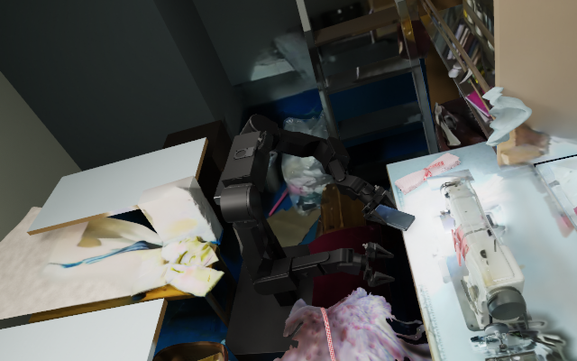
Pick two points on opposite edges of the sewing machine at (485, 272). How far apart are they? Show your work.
True size ~ 56.0 cm
Endpoints: (454, 171), (508, 346)
Size in the image = sqrt((508 - 454)**2 + (346 - 171)**2) = 183 px
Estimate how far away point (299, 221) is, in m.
2.871
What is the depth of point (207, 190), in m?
2.924
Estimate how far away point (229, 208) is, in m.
1.411
